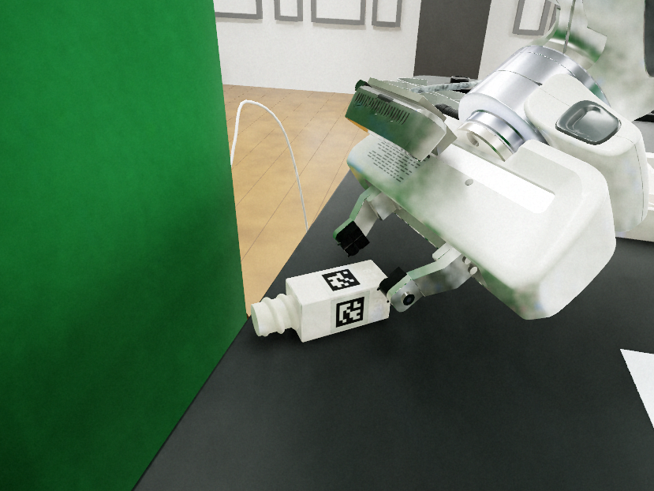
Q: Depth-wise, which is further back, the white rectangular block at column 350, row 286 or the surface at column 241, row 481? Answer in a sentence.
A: When the white rectangular block at column 350, row 286 and the surface at column 241, row 481 are compared by camera distance, the farther is the white rectangular block at column 350, row 286.
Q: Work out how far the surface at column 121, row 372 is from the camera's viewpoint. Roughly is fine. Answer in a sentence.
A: Along the camera's viewing axis, the surface at column 121, row 372 is 62 cm out.
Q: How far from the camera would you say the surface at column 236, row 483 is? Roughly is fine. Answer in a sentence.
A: Relative to the camera, the surface at column 236, row 483 sits at a depth of 21 cm.
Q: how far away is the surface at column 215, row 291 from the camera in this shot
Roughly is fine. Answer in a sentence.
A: Relative to the camera, the surface at column 215, row 291 sits at a depth of 83 cm.
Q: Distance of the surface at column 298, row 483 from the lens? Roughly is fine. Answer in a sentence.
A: The surface at column 298, row 483 has a depth from the camera of 20 cm.
